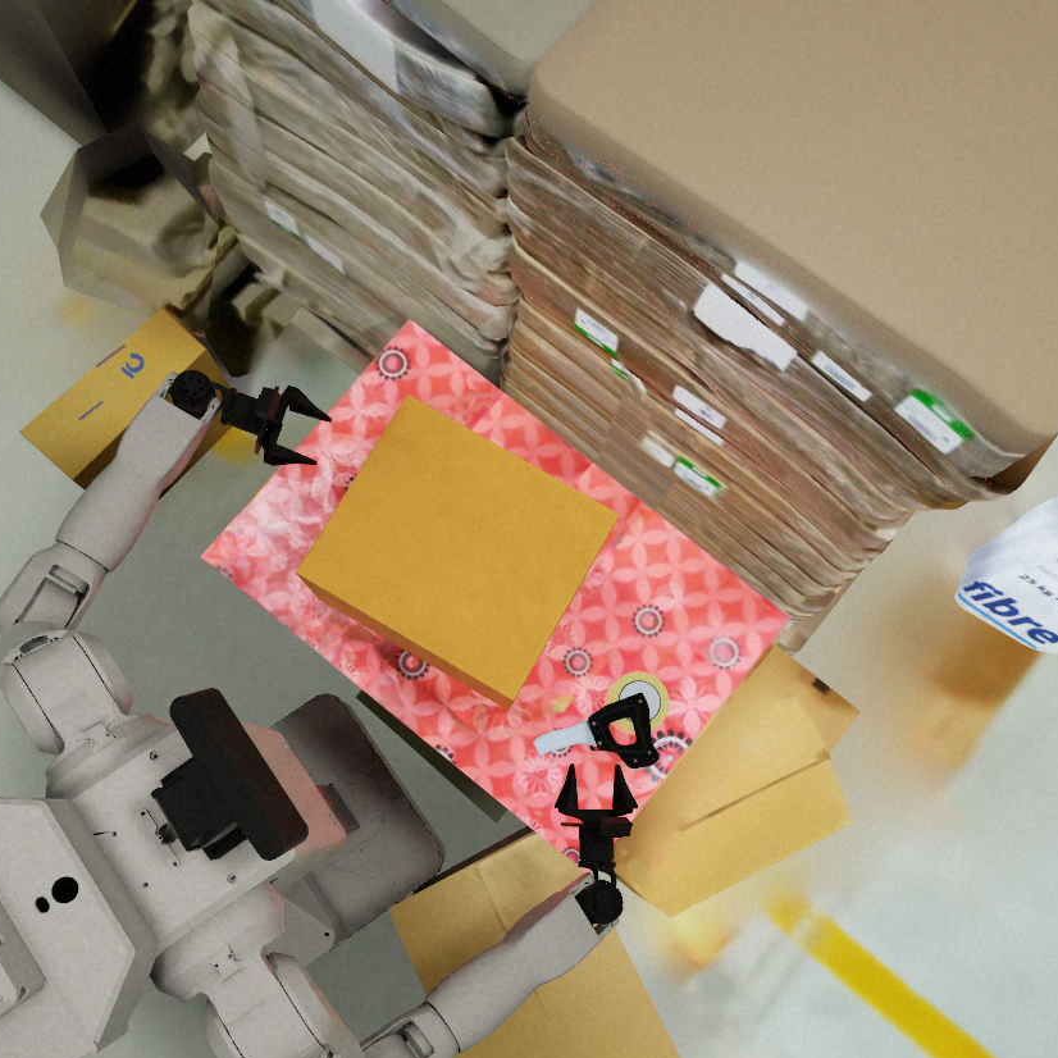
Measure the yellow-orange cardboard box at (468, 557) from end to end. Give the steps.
True size ≈ 41.2 cm
Endpoints: (348, 489), (564, 612)
Size in the image = √((564 − 348)² + (612 − 489)²) = 249 px
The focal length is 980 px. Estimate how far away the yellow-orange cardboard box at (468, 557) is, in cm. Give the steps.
Distance = focal length × true size ÷ size in the image = 980 × 41.2 ÷ 249 = 162.2 cm
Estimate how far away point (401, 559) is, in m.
1.61
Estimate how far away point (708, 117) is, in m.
1.14
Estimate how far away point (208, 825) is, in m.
0.92
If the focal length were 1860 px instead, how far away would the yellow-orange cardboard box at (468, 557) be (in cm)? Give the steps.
Distance = focal length × true size ÷ size in the image = 1860 × 41.2 ÷ 249 = 307.8 cm
